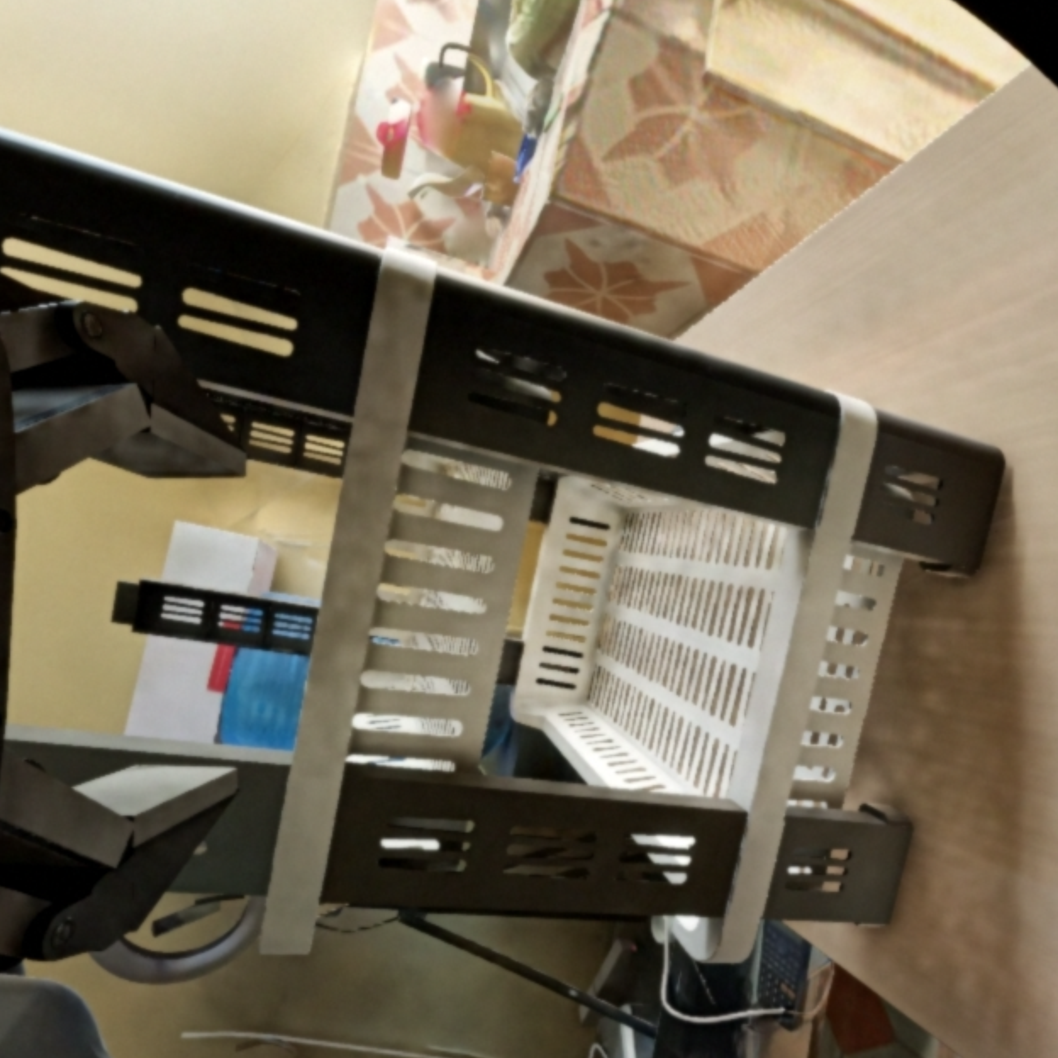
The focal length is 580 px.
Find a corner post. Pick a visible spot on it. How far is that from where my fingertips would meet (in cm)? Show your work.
Where the fingertips would meet: pixel (212, 619), depth ≈ 16.0 cm
Corner post: pixel (567, 339), depth ≈ 22.7 cm
Ahead = object depth - fingertip depth = 22.7 - 16.0 = 6.7 cm
Right of the fingertips ≈ 10.4 cm
Down from the fingertips ≈ -10.5 cm
Straight-line distance = sqrt(ahead^2 + right^2 + down^2) = sqrt(6.7^2 + 10.4^2 + (-10.5)^2) = 16.2 cm
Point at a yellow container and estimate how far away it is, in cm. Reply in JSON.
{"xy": [441, 92], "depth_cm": 99.3}
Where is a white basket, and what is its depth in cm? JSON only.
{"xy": [433, 665], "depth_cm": 25.1}
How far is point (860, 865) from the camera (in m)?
0.29
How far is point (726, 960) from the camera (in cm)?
28.2
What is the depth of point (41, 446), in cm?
9.2
